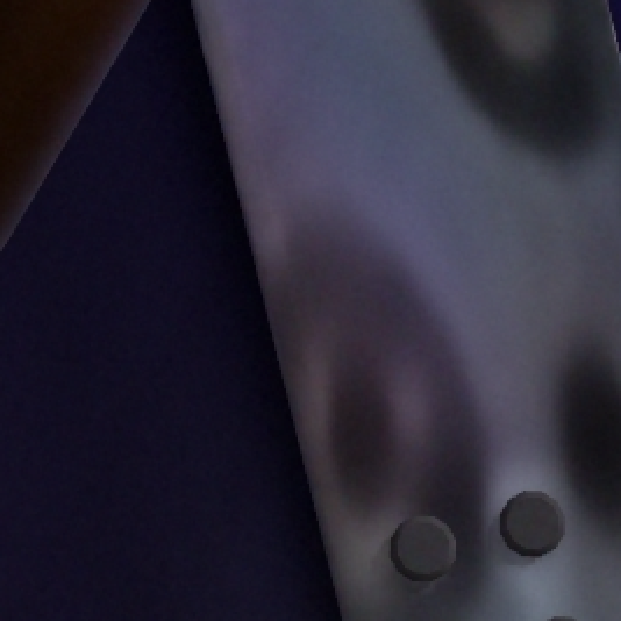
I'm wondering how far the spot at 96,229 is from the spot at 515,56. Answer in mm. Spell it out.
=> Fifty-nine millimetres.
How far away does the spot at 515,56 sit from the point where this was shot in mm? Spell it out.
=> Three hundred ninety-six millimetres.
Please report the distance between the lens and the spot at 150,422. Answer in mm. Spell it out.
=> Four hundred three millimetres.
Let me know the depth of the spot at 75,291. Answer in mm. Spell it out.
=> Four hundred five millimetres.
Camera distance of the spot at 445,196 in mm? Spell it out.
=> Three hundred ninety-two millimetres.
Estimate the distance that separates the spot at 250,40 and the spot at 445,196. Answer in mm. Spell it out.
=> Thirty-two millimetres.
